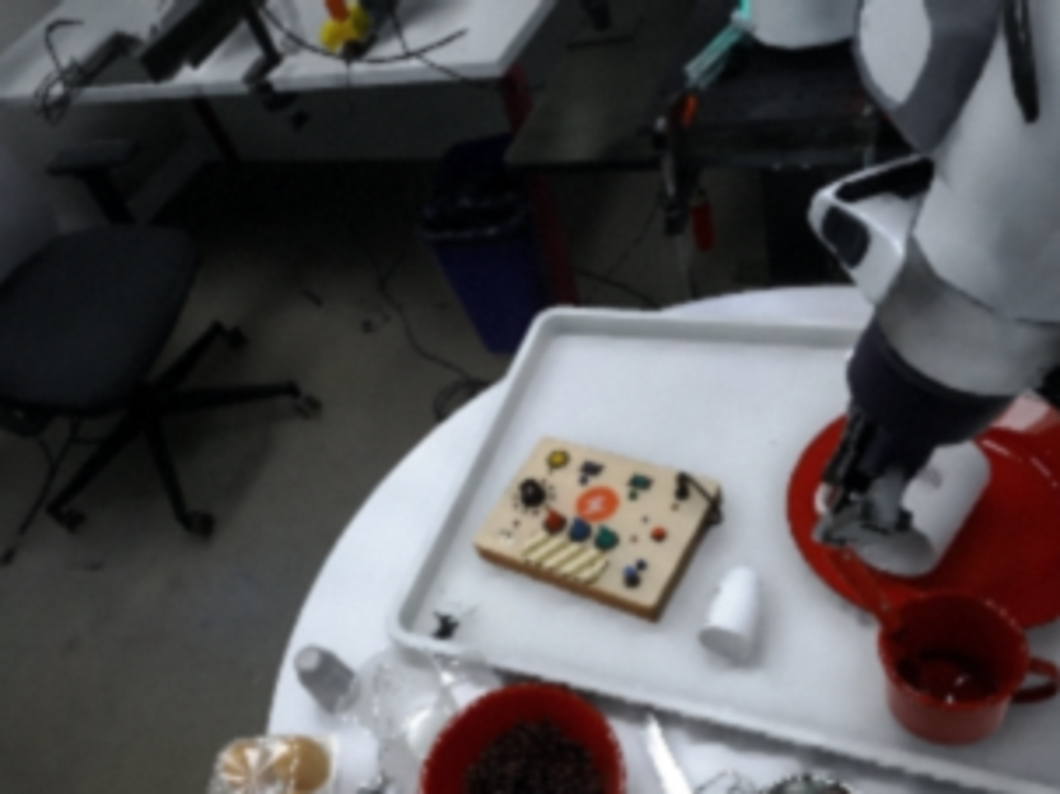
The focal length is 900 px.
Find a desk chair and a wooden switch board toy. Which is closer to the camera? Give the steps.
Desk chair: pixel (54, 358), depth ≈ 194.3 cm
Wooden switch board toy: pixel (536, 533), depth ≈ 84.9 cm
Compare the depths: 84.9 < 194.3
Closer: wooden switch board toy
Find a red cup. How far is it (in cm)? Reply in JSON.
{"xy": [991, 648], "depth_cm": 65.4}
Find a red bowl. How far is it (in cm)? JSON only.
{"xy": [467, 746], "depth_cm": 74.4}
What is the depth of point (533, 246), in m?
1.927
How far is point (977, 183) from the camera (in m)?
0.337
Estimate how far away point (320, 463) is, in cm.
217.2
